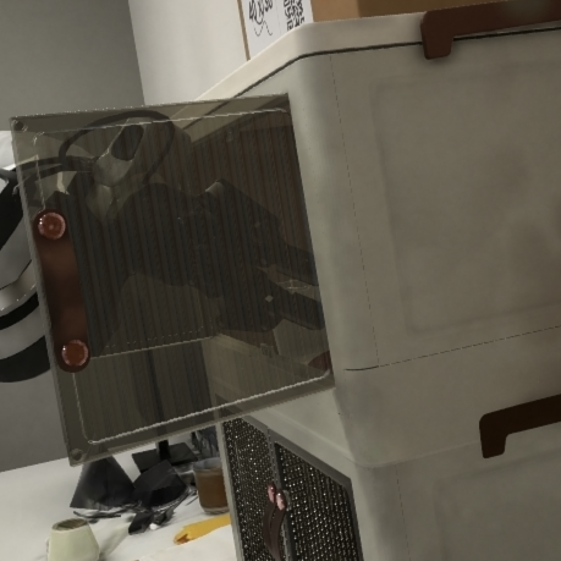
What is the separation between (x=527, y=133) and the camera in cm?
61.9

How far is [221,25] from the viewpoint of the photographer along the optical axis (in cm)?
193.3

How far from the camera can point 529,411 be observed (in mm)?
621

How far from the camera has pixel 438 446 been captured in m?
0.602

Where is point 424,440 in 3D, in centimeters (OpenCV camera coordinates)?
(9.4, 10.4, 59.9)

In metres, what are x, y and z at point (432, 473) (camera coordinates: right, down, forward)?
(0.099, 0.126, 0.601)

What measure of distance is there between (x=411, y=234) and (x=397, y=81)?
0.326 ft

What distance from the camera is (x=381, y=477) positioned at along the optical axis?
1.940 ft

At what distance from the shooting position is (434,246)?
0.600 meters

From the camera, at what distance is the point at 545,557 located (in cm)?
63.2

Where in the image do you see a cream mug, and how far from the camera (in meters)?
(67, 537), 1.967 meters

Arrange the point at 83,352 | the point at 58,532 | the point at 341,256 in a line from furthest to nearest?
the point at 58,532, the point at 341,256, the point at 83,352

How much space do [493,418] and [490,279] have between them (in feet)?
0.306

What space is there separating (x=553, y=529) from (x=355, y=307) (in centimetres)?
21.5

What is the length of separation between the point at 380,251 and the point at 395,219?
0.024 m

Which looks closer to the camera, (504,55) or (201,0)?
(504,55)

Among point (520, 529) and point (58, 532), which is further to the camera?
point (58, 532)

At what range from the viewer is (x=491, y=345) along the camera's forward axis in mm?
612
